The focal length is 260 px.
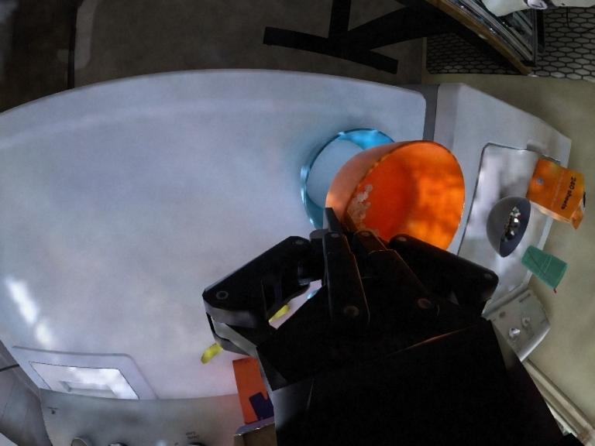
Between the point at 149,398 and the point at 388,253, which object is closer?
the point at 388,253

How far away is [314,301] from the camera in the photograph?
91 millimetres

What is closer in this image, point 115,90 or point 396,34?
point 115,90

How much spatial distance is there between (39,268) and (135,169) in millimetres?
206

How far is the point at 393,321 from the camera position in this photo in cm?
7.8

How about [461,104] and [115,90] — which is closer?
[115,90]

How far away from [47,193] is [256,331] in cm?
29.1

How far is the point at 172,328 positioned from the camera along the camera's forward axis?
31.0 cm

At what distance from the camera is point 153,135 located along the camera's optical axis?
0.707 feet

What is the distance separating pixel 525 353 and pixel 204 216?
35.92 inches

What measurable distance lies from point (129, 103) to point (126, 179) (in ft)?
0.249

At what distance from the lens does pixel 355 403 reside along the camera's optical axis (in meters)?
0.038

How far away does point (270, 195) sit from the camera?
27.7cm

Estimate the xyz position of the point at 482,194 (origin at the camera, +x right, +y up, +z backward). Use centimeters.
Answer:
(32.8, 5.0, -38.3)

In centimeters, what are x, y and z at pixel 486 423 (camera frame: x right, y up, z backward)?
(2.9, -3.1, -2.4)

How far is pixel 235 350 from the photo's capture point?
92 mm

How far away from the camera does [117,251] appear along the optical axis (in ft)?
0.810
